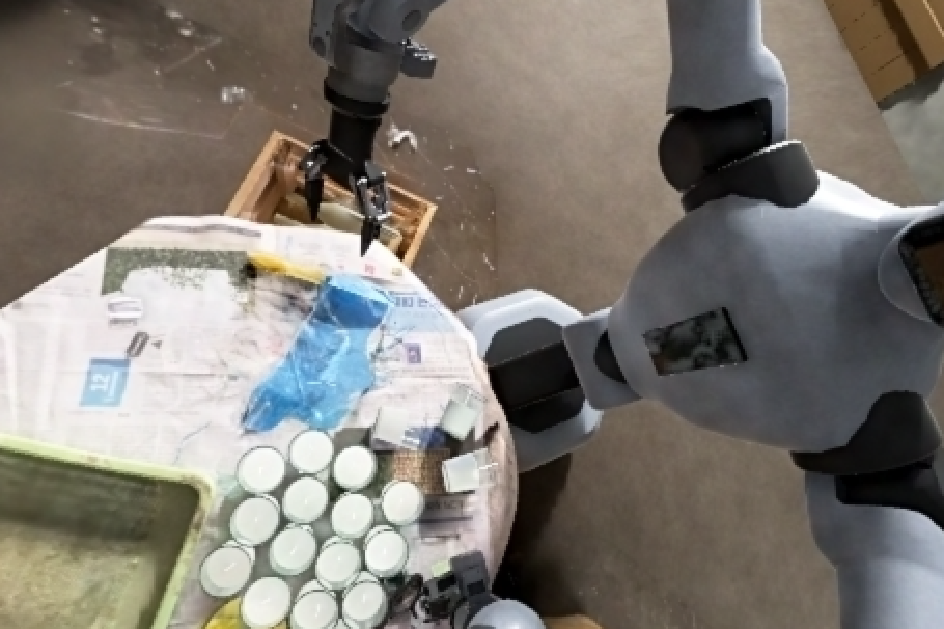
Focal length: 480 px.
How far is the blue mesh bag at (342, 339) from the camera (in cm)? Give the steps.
True size ≈ 27.6 cm
Edge pixels: (291, 419), (378, 286)
Size in pixels = √((378 - 291)² + (419 - 286)²) = 159 px
Distance = focal length × true size / size in pixels = 480 × 27.6 / 159 = 83.3 cm
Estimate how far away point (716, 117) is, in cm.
52.3
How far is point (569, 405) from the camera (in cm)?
140.8
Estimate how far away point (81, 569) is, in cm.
69.6
